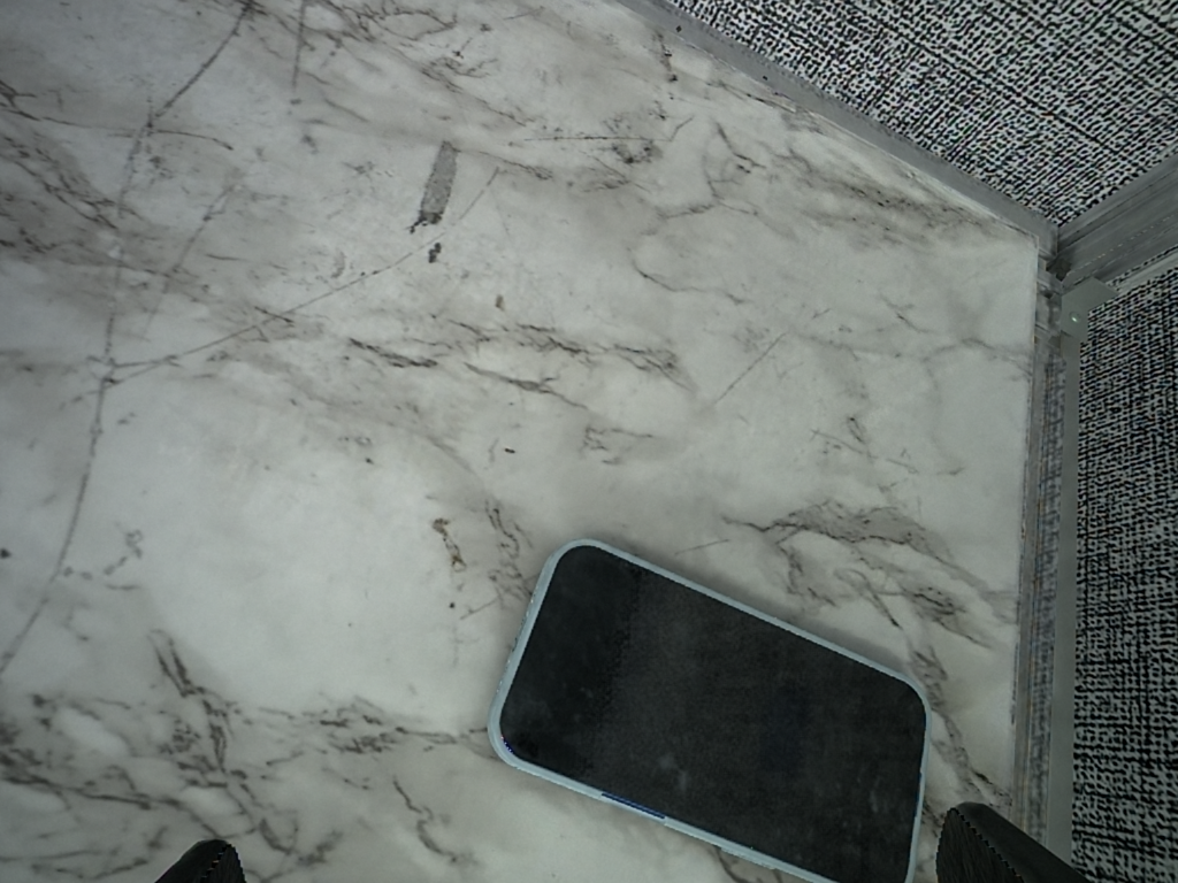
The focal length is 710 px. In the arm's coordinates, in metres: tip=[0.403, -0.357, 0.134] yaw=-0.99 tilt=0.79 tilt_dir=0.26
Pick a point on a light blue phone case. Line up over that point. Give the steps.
Light blue phone case: pixel (506, 757)
Going straight down, the gripper lands at: (456, 766)
Error right in the image ≈ 0.013 m
Error up in the image ≈ 0.003 m
Image right, in the arm's axes = (cos(yaw), sin(yaw)) = (cos(-0.99), sin(-0.99)) = (0.549, -0.836)
Image up, in the arm's axes = (-sin(yaw), cos(yaw)) = (0.836, 0.549)
Move = error right × image right + error up × image up = 0.013 × (0.549, -0.836) + 0.003 × (0.836, 0.549) = (0.010, -0.009) m
Goal = tip + move = (0.403, -0.357) + (0.010, -0.009) = (0.413, -0.366) m
Distance to move = √(0.010² + (-0.009)²) = 0.013 m
Lined up before the move (within 0.02 m)? 0.013 < 0.02, so yes
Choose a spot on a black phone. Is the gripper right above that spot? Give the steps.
Black phone: pixel (616, 638)
Going straight down, the gripper lands at: (456, 766)
Error right in the image ≈ 0.049 m
Error up in the image ≈ 0.036 m
Image right, in the arm's axes = (cos(yaw), sin(yaw)) = (cos(-0.99), sin(-0.99)) = (0.549, -0.836)
Image up, in the arm's axes = (-sin(yaw), cos(yaw)) = (0.836, 0.549)
Move = error right × image right + error up × image up = 0.049 × (0.549, -0.836) + 0.036 × (0.836, 0.549) = (0.057, -0.021) m
Goal = tip + move = (0.403, -0.357) + (0.057, -0.021) = (0.460, -0.378) m
Distance to move = √(0.057² + (-0.021)²) = 0.061 m
Lined up (within 0.02 m)? 0.061 ≥ 0.02, so no
